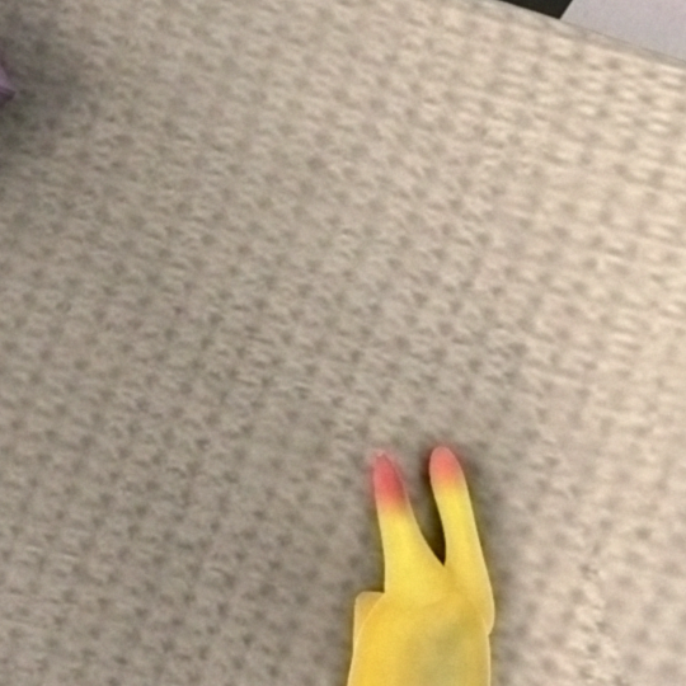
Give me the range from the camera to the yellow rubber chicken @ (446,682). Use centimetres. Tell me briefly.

The z-distance from the camera to the yellow rubber chicken @ (446,682) is 20.8 centimeters.

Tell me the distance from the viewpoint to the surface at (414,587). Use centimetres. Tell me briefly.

Seen from the camera, the surface at (414,587) lies at a depth of 21.5 centimeters.

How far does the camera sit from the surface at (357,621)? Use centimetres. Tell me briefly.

The distance from the camera to the surface at (357,621) is 23.1 centimeters.

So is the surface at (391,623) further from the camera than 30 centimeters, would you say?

No.

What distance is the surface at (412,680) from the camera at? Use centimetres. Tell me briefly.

The camera is separated from the surface at (412,680) by 20.8 centimeters.

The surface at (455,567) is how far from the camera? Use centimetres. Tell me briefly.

From where the picture was taken, the surface at (455,567) is about 22.3 centimeters away.

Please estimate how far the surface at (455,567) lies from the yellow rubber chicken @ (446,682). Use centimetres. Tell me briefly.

The straight-line distance between the surface at (455,567) and the yellow rubber chicken @ (446,682) is 2.9 centimeters.

